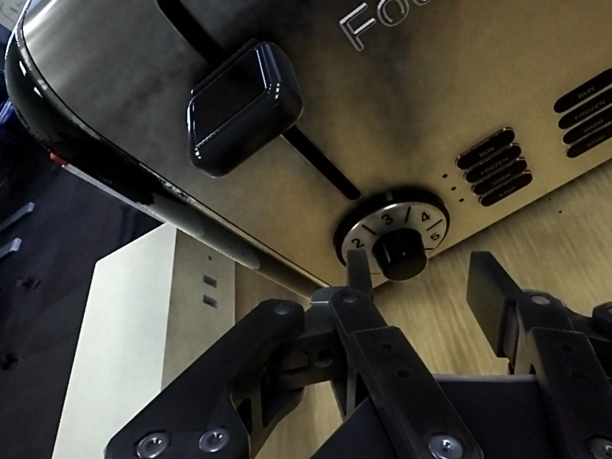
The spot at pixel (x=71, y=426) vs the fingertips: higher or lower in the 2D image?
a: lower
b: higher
a: lower
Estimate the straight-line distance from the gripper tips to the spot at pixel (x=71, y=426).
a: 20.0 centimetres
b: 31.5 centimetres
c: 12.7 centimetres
a: 20.0 centimetres
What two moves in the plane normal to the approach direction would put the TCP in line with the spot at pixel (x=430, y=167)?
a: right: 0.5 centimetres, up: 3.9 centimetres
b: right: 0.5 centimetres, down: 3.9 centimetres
a: right: 0.5 centimetres, up: 3.9 centimetres
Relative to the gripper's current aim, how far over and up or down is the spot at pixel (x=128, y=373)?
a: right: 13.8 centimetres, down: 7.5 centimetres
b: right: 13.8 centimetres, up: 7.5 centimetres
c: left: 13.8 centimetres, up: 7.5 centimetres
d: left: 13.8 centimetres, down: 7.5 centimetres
d: left: 13.8 centimetres, down: 7.5 centimetres
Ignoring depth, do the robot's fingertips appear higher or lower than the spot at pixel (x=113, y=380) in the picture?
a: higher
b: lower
a: higher
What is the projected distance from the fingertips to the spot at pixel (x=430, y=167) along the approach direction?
1.0 centimetres
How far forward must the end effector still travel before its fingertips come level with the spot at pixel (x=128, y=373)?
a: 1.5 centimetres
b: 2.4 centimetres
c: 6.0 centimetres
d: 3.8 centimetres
d: 3.8 centimetres
